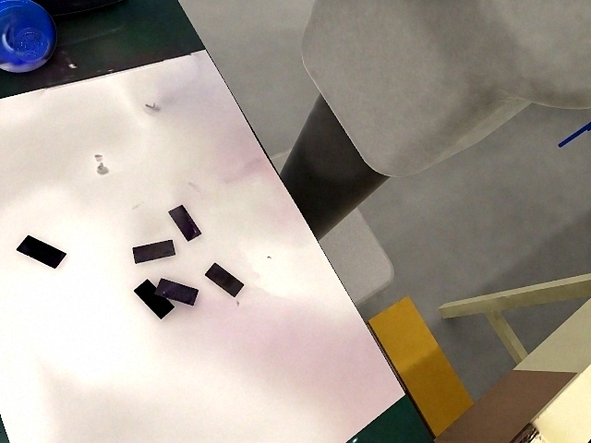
- less depth (point 530,207 vs point 306,370): Point 306,370.
- depth of point 490,229: 148.9 centimeters.
- nearest to cam (point 416,28|point 177,126): Point 416,28.
- distance from camera to point 440,203: 146.5 centimeters.
- depth at point 86,123: 41.7 centimeters.
